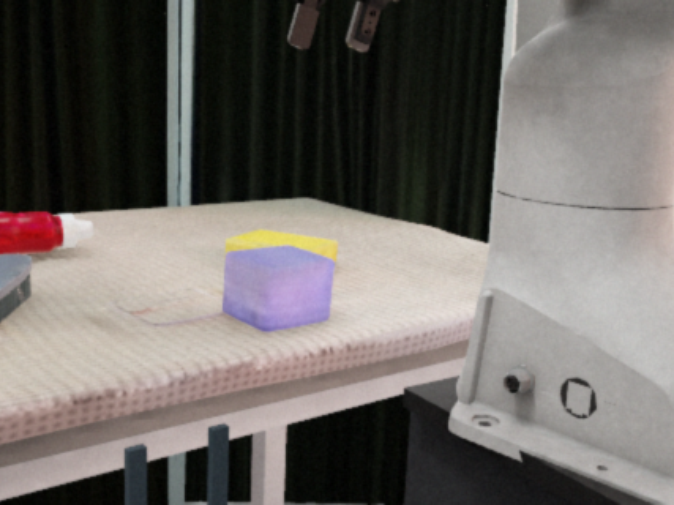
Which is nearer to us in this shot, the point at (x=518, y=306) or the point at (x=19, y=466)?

point at (x=518, y=306)

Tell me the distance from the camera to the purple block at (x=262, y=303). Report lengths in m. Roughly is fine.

0.70

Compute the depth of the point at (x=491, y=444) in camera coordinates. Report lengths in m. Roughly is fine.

0.49

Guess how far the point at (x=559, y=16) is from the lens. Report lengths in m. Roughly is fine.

0.54

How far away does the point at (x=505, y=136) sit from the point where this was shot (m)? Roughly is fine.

0.52

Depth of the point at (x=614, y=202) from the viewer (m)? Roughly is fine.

0.48

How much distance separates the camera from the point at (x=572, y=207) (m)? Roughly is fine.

0.48

